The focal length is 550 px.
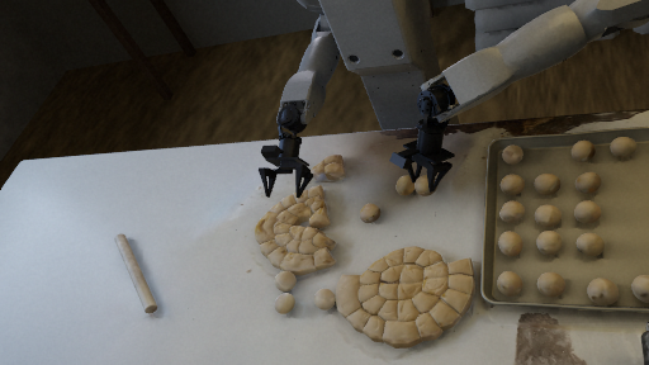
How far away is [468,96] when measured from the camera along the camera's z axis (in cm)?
116.2

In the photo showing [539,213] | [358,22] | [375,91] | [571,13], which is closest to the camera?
[571,13]

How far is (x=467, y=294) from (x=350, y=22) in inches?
27.41

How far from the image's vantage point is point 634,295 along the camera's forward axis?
1.088 meters

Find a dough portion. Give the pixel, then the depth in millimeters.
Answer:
(284,216), 1506 millimeters

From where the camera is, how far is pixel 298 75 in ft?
5.211

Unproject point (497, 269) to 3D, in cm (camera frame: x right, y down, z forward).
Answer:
(38.2, 19.2, 122.2)

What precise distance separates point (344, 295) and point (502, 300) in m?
0.352

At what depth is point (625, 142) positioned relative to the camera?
4.163ft

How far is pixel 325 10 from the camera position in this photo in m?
1.343

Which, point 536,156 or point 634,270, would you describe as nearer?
point 634,270

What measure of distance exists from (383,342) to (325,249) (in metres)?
0.291

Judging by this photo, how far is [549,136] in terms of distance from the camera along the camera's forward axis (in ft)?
4.483

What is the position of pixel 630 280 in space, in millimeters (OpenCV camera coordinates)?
(613, 197, 1110)

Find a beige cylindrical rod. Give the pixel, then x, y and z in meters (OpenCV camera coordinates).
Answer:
[145, 290], at (-0.492, 0.297, 1.520)

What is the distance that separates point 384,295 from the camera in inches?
49.22

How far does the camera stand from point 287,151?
1.479 metres

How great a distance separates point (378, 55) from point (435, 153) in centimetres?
32.2

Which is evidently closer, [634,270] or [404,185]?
[634,270]
